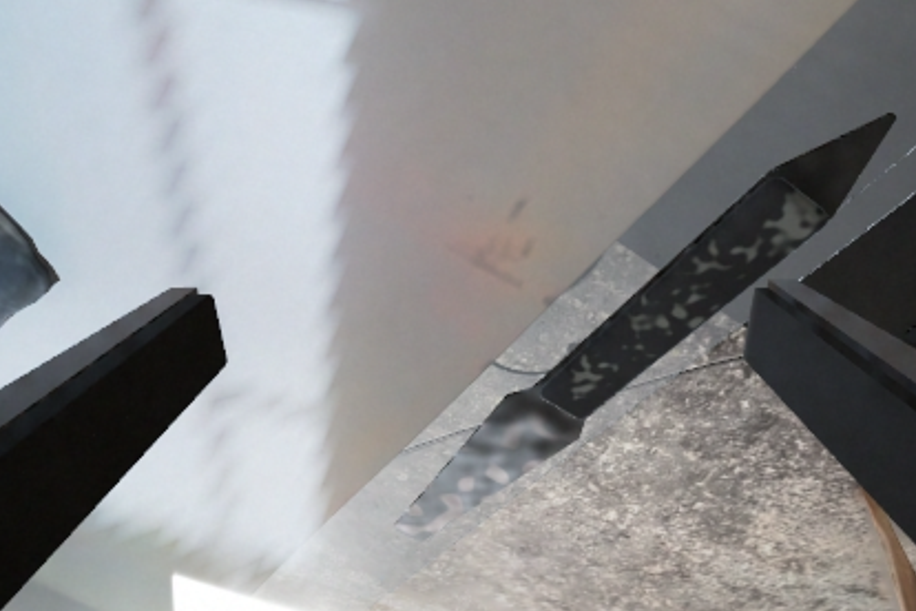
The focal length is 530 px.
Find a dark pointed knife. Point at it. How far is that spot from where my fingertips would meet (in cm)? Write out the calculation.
Where the fingertips would meet: pixel (482, 325), depth: about 8.4 cm
Dark pointed knife: pixel (779, 222), depth: about 11.5 cm
Forward = object depth - fingertip depth = 11.5 - 8.4 = 3.1 cm
Right of the fingertips: about 6.4 cm
Down from the fingertips: about -2.0 cm
Distance = sqrt(forward^2 + right^2 + down^2) = sqrt(3.1^2 + 6.4^2 + (-2.0)^2) = 7.4 cm
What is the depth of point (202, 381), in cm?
7.8
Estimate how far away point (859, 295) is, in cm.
65.6
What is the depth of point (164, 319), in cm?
7.2
